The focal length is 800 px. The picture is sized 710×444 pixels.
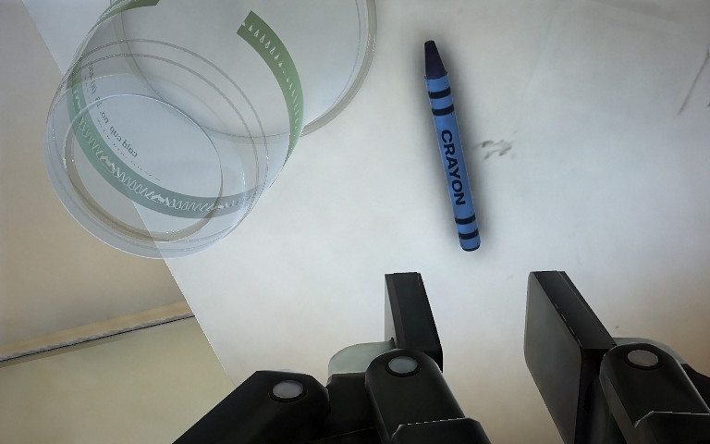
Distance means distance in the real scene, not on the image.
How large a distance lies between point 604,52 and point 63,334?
0.520m

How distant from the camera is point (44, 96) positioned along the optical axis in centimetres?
55.0

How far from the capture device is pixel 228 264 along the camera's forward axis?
34.4 centimetres

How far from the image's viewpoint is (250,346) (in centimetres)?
36.7

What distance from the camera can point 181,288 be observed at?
354mm

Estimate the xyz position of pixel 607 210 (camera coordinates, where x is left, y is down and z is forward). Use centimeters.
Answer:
(-9.8, -0.4, 31.0)

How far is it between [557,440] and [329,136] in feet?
0.603

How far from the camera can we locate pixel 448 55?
285 millimetres

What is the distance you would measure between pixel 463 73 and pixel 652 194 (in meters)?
0.087

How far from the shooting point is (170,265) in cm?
34.8

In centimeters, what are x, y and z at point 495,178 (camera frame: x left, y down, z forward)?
(-5.4, -1.7, 30.8)

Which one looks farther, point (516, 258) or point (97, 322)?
point (97, 322)

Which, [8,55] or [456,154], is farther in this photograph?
[8,55]

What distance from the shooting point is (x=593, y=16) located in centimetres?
27.2

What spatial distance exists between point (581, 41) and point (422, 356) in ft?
0.602

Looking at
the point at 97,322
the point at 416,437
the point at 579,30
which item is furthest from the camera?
the point at 97,322

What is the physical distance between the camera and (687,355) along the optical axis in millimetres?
341
